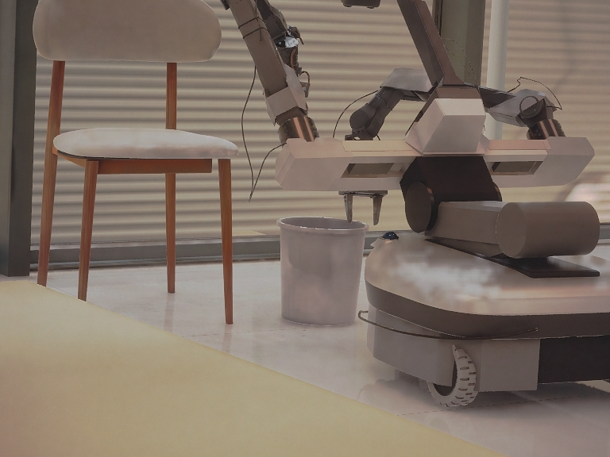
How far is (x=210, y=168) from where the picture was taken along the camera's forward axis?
4.197 m

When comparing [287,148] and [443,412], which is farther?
[287,148]

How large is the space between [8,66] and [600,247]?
2198 millimetres

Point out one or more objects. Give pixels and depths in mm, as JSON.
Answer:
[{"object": "grey trash bin", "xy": [327, 243], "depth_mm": 4236}, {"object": "white chair", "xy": [116, 153], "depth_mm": 4057}]

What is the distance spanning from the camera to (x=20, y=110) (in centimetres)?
469.8

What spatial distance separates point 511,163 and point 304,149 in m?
0.536

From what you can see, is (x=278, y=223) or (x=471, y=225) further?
(x=278, y=223)

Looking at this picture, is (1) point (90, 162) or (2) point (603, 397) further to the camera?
(1) point (90, 162)

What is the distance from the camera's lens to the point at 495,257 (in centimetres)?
366.8

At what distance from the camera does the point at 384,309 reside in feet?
11.846

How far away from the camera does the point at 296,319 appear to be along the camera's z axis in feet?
14.078

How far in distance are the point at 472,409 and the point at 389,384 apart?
245mm

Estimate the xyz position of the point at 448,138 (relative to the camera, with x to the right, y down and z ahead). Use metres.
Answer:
(0.316, -0.199, 3.893)

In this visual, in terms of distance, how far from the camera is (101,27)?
14.442 feet

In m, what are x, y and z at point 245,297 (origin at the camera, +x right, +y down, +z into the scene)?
(-0.155, 0.180, 4.618)

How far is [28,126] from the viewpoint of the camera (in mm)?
4718

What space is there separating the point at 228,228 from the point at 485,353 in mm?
971

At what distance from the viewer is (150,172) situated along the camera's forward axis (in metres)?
4.143
